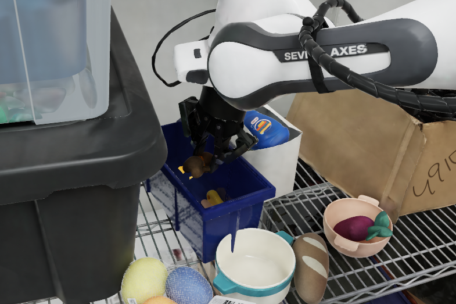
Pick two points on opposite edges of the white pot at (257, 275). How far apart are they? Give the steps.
Real size ≈ 11.9 cm
Edge pixels: (215, 265), (293, 272)
Size in the image = √((293 - 215)² + (272 - 265)²) = 78 px
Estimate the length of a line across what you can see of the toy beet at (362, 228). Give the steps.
Real size ≈ 4.3 cm
Edge pixels: (360, 215), (364, 239)
Size in the image = √((364 - 360)² + (239 - 215)²) = 24 px
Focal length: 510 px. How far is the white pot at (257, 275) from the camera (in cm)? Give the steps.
Distance from the camera = focal length · real size / size in the image = 510 · 11.9 / 78 = 77.8 cm
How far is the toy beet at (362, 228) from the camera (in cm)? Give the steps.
Distance from the camera = focal length · real size / size in the image = 510 · 4.3 / 24 = 91.4 cm
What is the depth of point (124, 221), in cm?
70.5
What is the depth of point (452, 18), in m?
0.444
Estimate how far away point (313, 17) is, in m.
0.499
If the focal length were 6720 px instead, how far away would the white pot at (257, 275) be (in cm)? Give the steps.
Distance from the camera = focal length · real size / size in the image = 6720 · 11.9 / 78 = 1025.2 cm
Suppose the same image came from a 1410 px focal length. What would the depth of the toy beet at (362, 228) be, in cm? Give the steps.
Distance from the camera = focal length · real size / size in the image = 1410 · 4.3 / 24 = 252.6 cm
